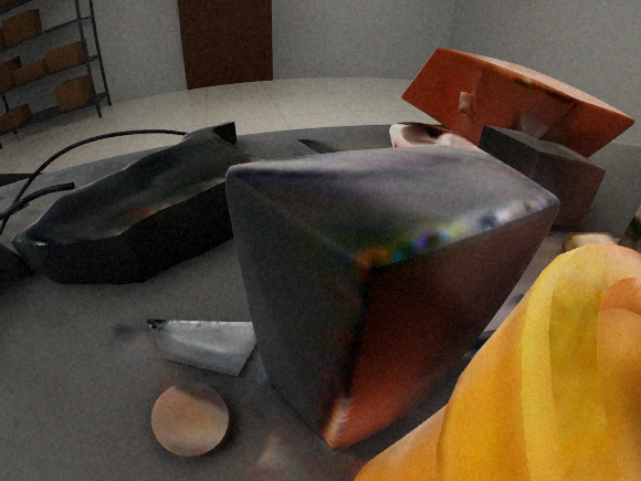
Q1. Please compute the straight-line distance between the dark box at <375, 325> and the wooden disc at <200, 411>.
1) 18 centimeters 2) 12 centimeters
A1. 2

Q2. the depth at the black pouch at <158, 216>?
1) 4 centimeters 2) 9 centimeters 3) 18 centimeters 4) 2 centimeters
A2. 3

Q3. From where this photo was taken, how far away is the wooden disc at <200, 411>?
1) 3 centimeters 2) 5 centimeters 3) 13 centimeters 4) 8 centimeters
A3. 3

Q4. Guess how far the surface at <339, 403> is from the lens.
1) 36 centimeters 2) 18 centimeters 3) 9 centimeters 4) 4 centimeters
A4. 3

Q5. Does the camera see the flat silver-grey sheet at <192, 337> at a greater distance than the dark box at <375, 325>?
1) No 2) Yes
A5. 2

Q6. Distance from camera: which is greater, the surface at <245, 198> or the surface at <609, 111>?
1) the surface at <245, 198> 2) the surface at <609, 111>
A6. 2

Q7. Depth order question: does the surface at <159, 343> come after the surface at <292, 217> going away from the camera?
1) Yes 2) No
A7. 1

